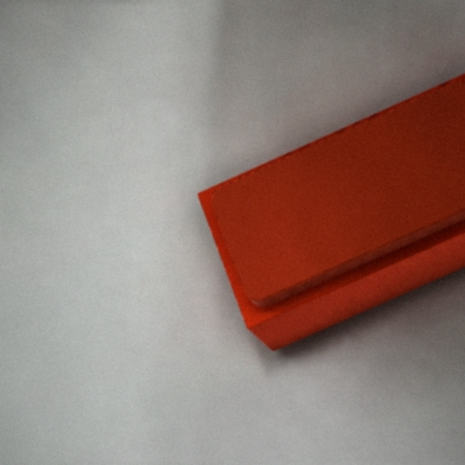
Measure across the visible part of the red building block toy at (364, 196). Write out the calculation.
Real size ≈ 3.7 cm
Edge pixels: (336, 131), (406, 292)
Size in the image = √((406 - 336)² + (292 - 131)²) = 176 px
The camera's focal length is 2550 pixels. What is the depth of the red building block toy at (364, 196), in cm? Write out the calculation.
Distance = focal length × real size / size in the image = 2550 × 3.7 / 176 = 53.6 cm
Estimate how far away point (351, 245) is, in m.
0.513
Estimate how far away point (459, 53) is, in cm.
54.6
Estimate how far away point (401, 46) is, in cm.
55.0
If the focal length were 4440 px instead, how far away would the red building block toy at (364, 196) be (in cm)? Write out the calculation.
Distance = focal length × real size / size in the image = 4440 × 3.7 / 176 = 93.3 cm
